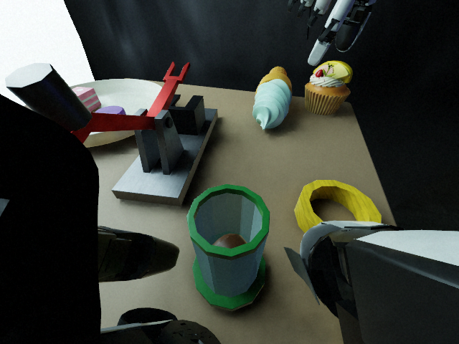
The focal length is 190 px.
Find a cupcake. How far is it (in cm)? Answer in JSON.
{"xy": [335, 77], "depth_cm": 27.8}
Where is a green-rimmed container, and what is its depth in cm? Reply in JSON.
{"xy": [226, 207], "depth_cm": 11.4}
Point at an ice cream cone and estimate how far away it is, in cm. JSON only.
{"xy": [277, 92], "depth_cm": 26.6}
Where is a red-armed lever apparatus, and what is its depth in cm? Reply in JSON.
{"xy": [46, 93], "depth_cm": 7.7}
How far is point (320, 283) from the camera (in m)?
0.067
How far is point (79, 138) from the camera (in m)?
0.096
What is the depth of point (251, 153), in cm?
23.5
